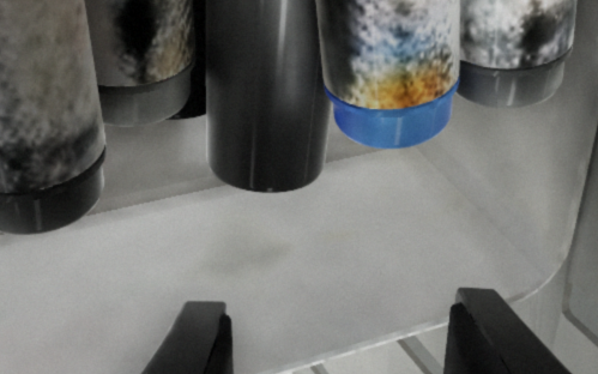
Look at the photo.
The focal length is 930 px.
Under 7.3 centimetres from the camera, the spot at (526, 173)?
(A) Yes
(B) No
(B) No
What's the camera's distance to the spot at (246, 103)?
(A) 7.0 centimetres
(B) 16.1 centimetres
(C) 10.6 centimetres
(C) 10.6 centimetres
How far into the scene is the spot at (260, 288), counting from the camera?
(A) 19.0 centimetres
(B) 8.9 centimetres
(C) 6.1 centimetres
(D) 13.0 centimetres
(D) 13.0 centimetres
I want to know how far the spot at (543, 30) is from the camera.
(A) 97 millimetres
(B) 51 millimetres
(A) 97 millimetres
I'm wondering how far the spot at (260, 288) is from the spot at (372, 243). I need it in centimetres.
1.9 centimetres
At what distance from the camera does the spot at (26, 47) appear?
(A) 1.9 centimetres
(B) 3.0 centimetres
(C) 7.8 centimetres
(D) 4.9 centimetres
(C) 7.8 centimetres
